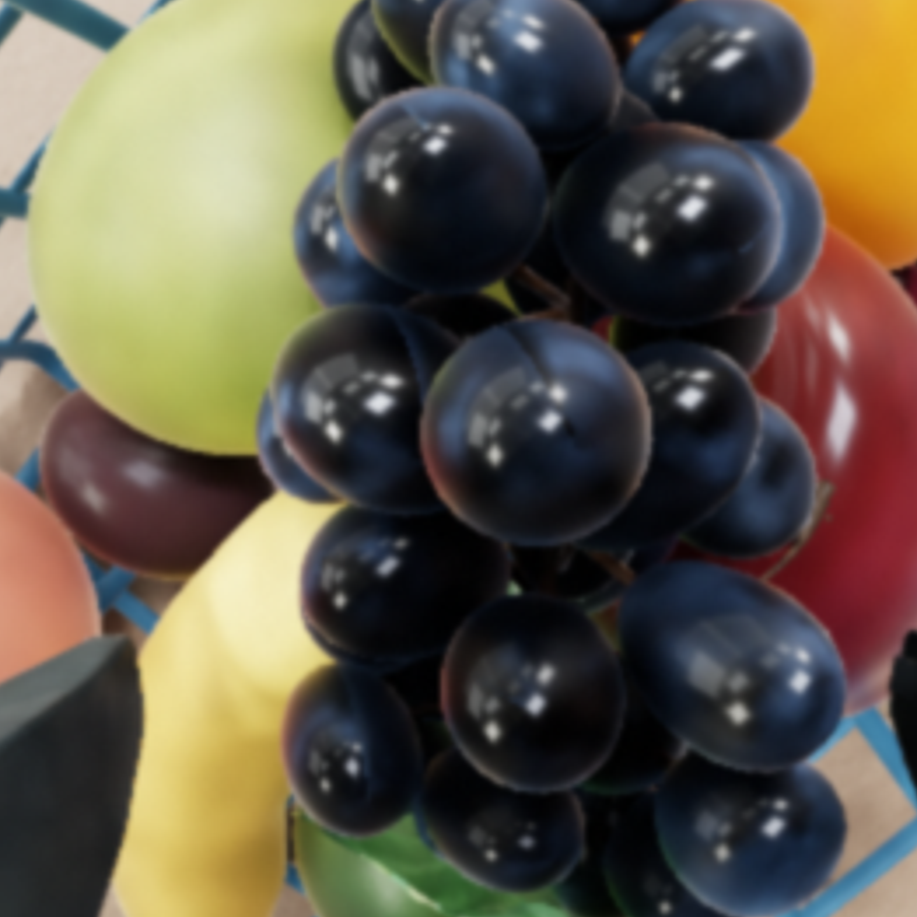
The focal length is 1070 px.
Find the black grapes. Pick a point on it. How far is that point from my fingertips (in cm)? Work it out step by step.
Where the fingertips would meet: at (542, 685), depth ≈ 11.1 cm
Black grapes: at (498, 425), depth ≈ 6.9 cm
Ahead = object depth - fingertip depth = 6.9 - 11.1 = -4.2 cm
Right of the fingertips ≈ -0.7 cm
Down from the fingertips ≈ -2.2 cm
Straight-line distance = √(ahead² + right² + down²) = √((-4.2)² + (-0.7)² + (-2.2)²) = 4.8 cm
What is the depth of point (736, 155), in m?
0.08
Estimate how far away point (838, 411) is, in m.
0.13
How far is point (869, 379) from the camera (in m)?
0.13
